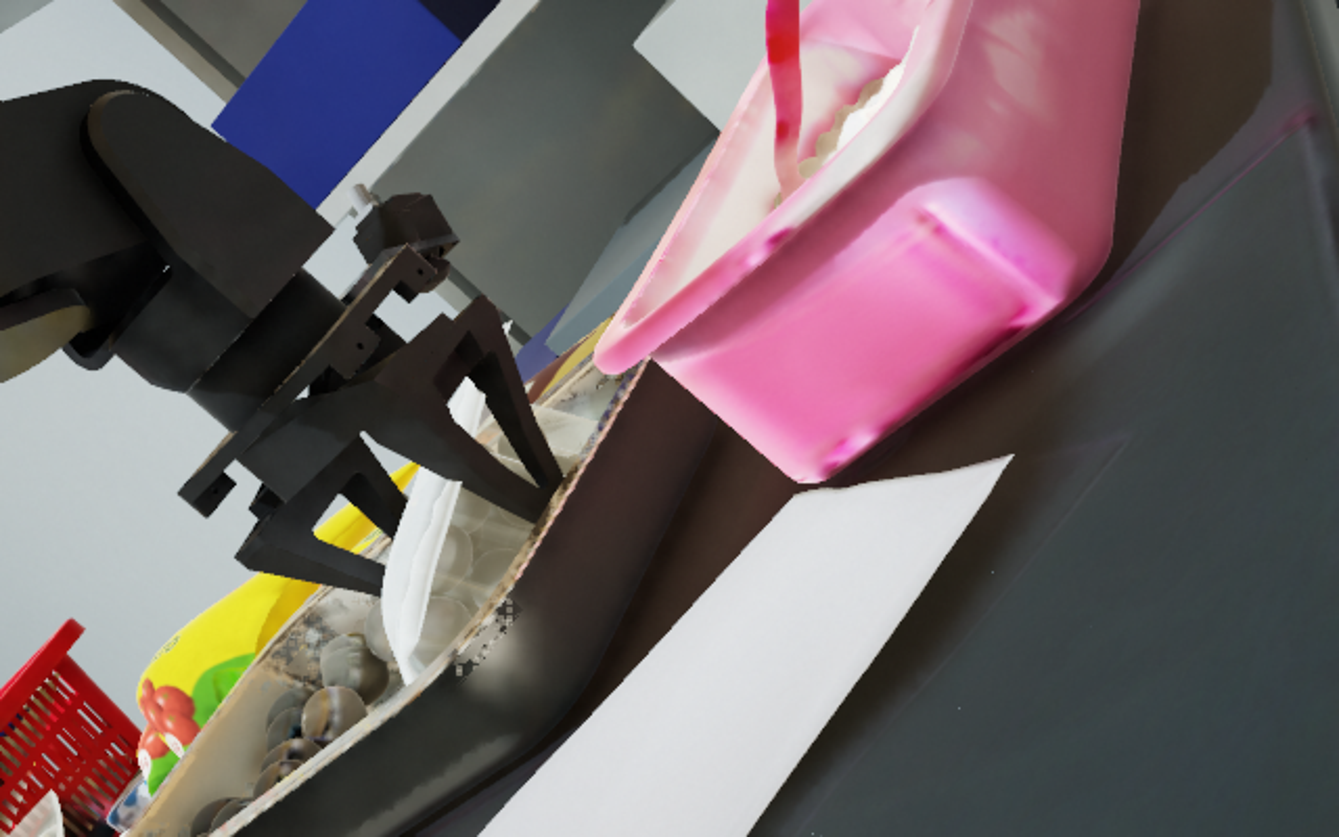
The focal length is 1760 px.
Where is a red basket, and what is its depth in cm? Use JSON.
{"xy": [107, 710], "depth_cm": 111.8}
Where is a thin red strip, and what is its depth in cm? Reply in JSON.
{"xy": [791, 122], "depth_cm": 49.9}
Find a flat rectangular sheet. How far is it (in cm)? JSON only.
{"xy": [710, 737], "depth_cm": 40.0}
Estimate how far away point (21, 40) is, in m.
2.30
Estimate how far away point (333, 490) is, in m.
0.62
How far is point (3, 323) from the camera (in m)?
0.50
